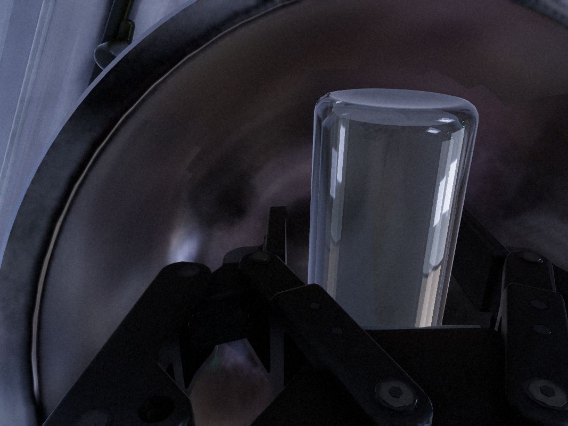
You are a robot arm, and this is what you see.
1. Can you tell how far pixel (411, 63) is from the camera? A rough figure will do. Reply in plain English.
That's 5 inches.
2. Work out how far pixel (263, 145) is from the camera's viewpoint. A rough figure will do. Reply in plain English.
It's roughly 7 inches from the lens.
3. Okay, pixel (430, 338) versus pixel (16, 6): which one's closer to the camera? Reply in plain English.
Should be pixel (430, 338).
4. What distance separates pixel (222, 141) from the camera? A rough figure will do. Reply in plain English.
Approximately 6 inches.
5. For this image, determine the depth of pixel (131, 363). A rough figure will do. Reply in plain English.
3 inches, roughly.
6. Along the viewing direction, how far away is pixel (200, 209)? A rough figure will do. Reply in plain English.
7 inches from the camera.
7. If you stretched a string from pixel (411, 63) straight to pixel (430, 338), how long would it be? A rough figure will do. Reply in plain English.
Close to 3 inches.
